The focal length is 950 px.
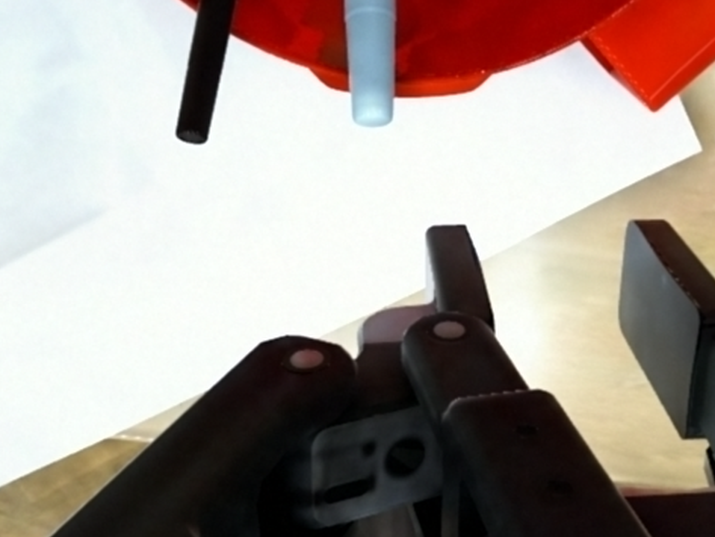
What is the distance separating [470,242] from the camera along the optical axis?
155 millimetres

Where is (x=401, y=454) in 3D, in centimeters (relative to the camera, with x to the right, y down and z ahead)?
(0.6, 2.3, 12.0)

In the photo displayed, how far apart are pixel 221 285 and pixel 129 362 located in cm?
3.9

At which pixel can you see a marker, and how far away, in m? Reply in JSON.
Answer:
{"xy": [363, 38], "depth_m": 0.178}

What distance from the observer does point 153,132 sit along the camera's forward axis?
0.898 ft

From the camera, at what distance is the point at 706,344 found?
132 mm

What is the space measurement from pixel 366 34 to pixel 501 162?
0.353 feet

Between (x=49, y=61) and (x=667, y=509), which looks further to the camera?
(x=49, y=61)

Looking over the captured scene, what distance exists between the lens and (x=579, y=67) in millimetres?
262

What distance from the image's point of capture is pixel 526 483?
0.09 m

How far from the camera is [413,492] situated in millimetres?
123

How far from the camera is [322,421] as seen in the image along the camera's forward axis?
112mm

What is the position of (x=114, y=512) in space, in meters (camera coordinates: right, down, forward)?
(-0.022, 0.022, 0.092)

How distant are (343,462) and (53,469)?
2.123ft

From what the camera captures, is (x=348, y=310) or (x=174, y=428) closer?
(x=174, y=428)

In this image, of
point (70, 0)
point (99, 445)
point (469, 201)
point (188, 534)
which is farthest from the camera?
point (99, 445)

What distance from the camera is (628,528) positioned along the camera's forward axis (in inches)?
3.18

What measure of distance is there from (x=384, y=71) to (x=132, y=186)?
0.12 meters
